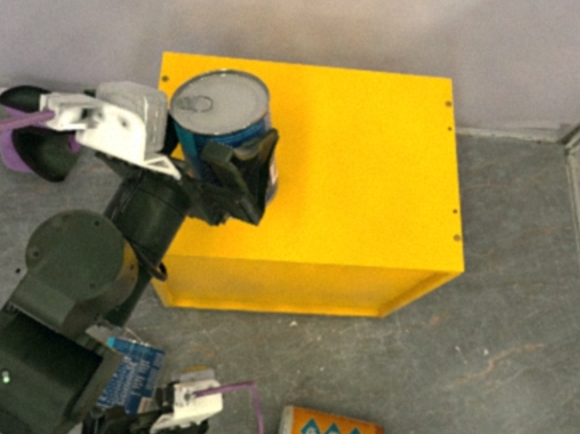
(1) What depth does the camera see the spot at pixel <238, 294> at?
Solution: About 35.1 inches
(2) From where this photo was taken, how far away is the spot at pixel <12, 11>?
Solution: About 33.5 inches
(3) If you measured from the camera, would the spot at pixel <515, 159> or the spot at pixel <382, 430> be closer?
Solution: The spot at pixel <382, 430>
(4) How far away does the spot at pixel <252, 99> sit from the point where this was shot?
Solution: About 20.2 inches
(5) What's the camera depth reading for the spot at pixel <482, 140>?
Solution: About 43.3 inches
